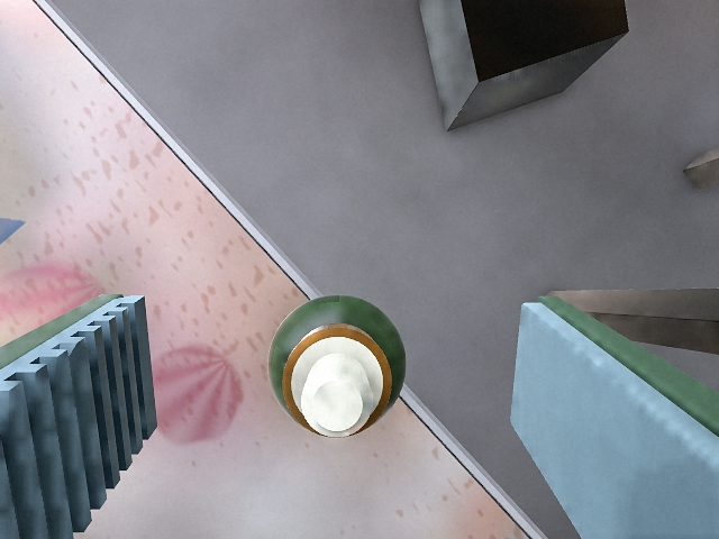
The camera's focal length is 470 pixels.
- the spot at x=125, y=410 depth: 7.1cm
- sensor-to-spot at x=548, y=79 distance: 55.6cm
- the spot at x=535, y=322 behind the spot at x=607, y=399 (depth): 2.0cm
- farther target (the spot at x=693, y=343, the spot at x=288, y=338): the spot at x=693, y=343
